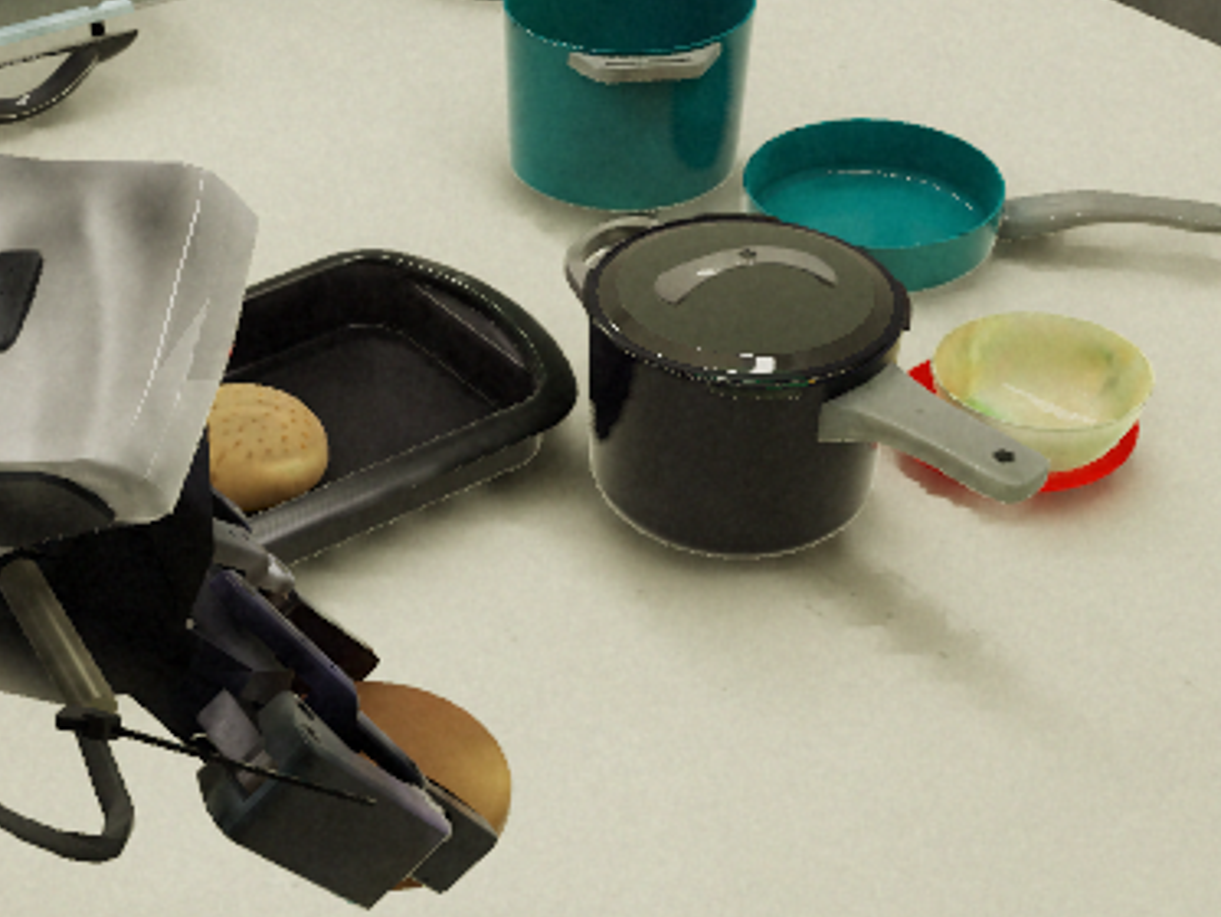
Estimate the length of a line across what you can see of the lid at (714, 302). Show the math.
True size ~ 11.1 cm
Opposite edges: (590, 302), (903, 302)
Size in the image = 903 - 590 = 313 px
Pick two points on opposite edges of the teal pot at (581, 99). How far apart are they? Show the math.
True size ~ 10.9 cm
Opposite edges: (504, 70), (748, 70)
Size in the image = 748 - 504 = 244 px
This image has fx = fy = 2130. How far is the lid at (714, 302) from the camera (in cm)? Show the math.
Depth = focal length * true size / size in the image = 2130 * 11.1 / 313 = 75.5 cm
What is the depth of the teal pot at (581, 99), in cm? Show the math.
Depth = focal length * true size / size in the image = 2130 * 10.9 / 244 = 95.2 cm
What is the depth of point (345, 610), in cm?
77.1
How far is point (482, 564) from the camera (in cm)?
78.9
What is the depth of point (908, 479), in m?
0.820
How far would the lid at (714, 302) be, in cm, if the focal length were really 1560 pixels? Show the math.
Depth = focal length * true size / size in the image = 1560 * 11.1 / 313 = 55.3 cm
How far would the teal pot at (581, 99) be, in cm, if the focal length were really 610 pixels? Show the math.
Depth = focal length * true size / size in the image = 610 * 10.9 / 244 = 27.2 cm
